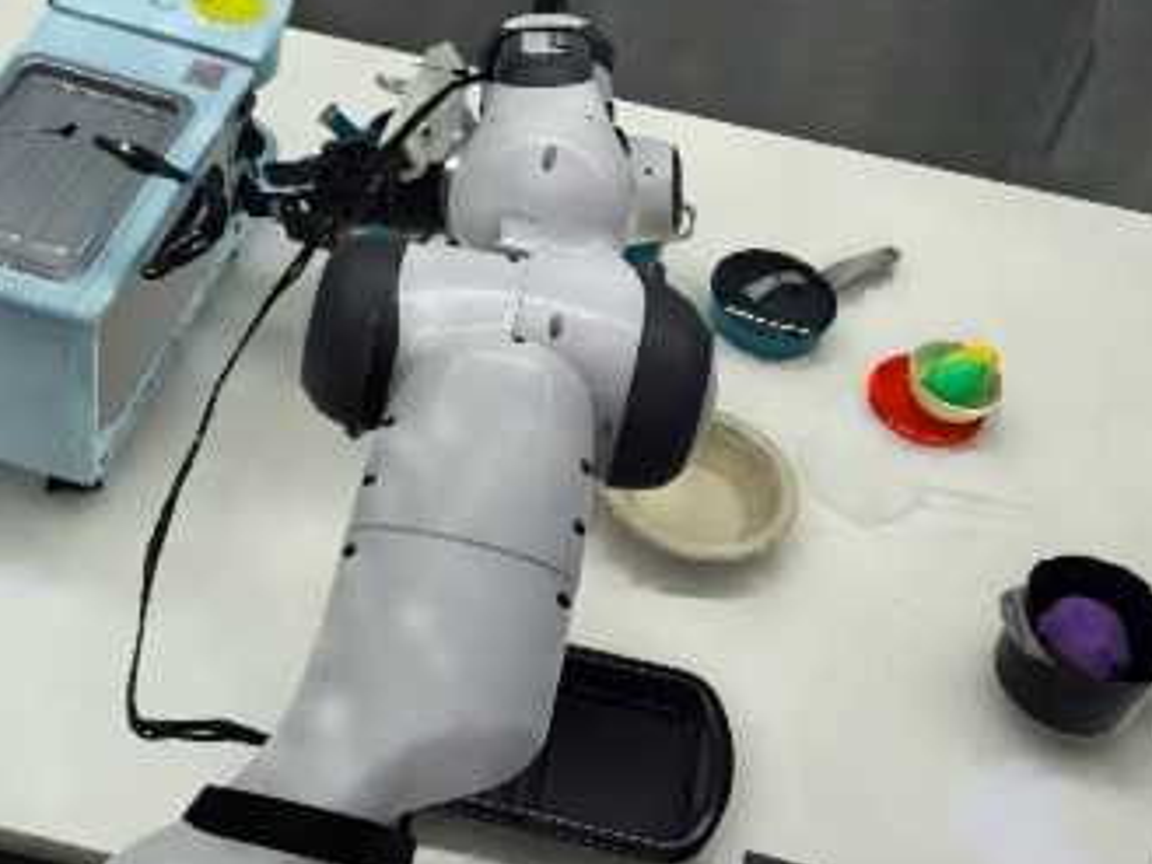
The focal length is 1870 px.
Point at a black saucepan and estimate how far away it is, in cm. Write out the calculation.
Location: (1020, 676)
Endpoints: (1063, 556), (1150, 695)
Apparent span = sqrt((1150 - 1063)**2 + (695 - 556)**2) = 164 px
Actual span ~ 11.7 cm
Distance from the camera = focal length * actual span / apparent span = 1870 * 11.7 / 164 = 133.4 cm
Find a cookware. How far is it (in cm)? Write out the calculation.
Location: (765, 306)
Endpoints: (717, 265), (832, 323)
Apparent span = sqrt((832 - 717)**2 + (323 - 265)**2) = 129 px
Actual span ~ 11.2 cm
Distance from the camera = focal length * actual span / apparent span = 1870 * 11.2 / 129 = 162.4 cm
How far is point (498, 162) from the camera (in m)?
0.995
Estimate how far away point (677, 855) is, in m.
1.216
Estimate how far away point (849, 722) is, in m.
1.350
